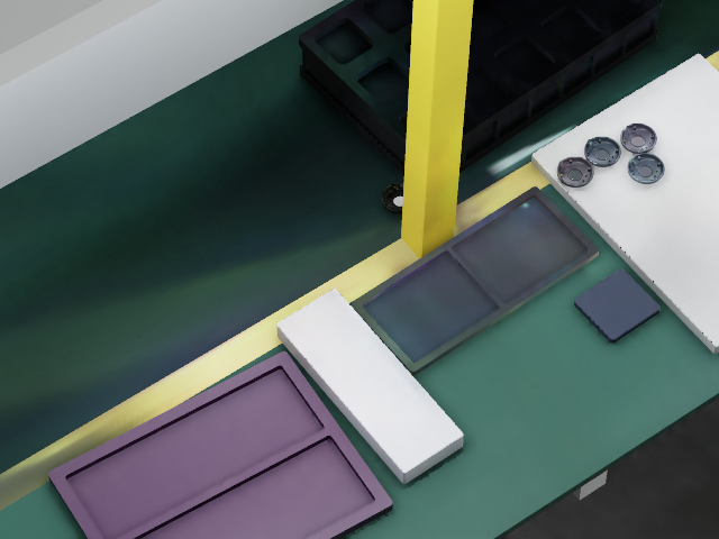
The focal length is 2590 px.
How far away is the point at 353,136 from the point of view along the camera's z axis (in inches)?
121.34

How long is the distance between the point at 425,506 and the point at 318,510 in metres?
0.115

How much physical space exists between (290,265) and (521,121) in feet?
1.095

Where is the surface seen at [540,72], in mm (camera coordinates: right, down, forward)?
(214, -232, 3057)

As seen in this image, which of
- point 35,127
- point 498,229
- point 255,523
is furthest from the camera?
point 498,229

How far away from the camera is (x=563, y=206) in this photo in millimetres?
3020

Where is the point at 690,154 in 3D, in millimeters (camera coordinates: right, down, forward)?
(388, -135, 3039)

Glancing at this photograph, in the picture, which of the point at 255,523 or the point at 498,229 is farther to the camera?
the point at 498,229

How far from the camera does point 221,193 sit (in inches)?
119.52

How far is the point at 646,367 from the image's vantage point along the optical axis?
2.894 meters

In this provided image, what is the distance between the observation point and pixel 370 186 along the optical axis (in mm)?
3040

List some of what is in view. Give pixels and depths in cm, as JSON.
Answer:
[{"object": "white rectangular block", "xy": [309, 332], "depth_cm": 289.1}, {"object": "dark flat square block", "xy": [611, 318], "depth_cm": 292.1}, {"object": "dark tray", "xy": [417, 309], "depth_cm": 293.6}]

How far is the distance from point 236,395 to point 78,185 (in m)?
0.353

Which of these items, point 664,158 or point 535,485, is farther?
point 664,158

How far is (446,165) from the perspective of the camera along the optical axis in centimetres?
284.4

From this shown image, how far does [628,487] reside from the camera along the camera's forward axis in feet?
12.026

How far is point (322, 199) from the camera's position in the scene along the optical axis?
303.0 cm

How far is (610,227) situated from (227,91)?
1.633ft
